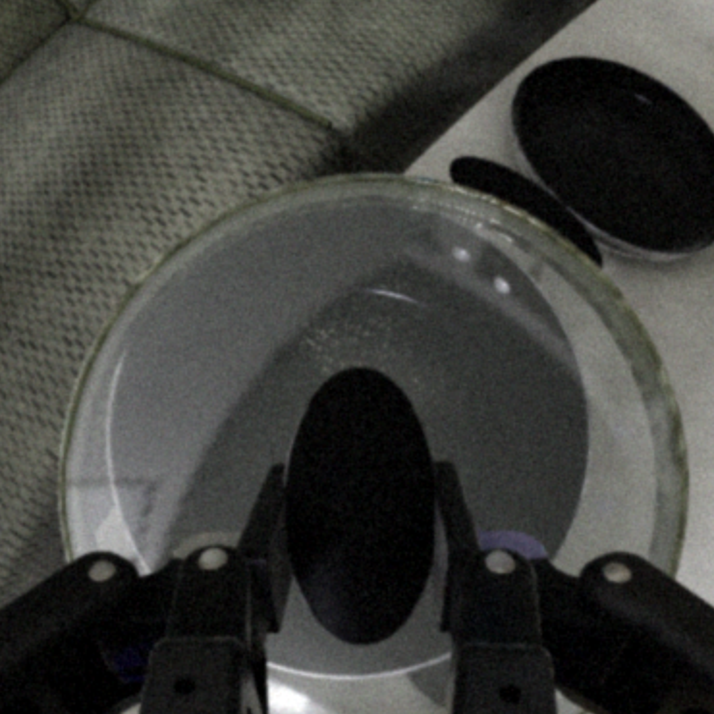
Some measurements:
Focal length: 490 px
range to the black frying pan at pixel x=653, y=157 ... 0.354 m
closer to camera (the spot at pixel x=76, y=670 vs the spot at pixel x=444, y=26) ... the spot at pixel x=76, y=670
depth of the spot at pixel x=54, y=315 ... 0.391 m
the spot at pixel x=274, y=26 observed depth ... 0.472 m
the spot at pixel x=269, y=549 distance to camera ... 0.083 m
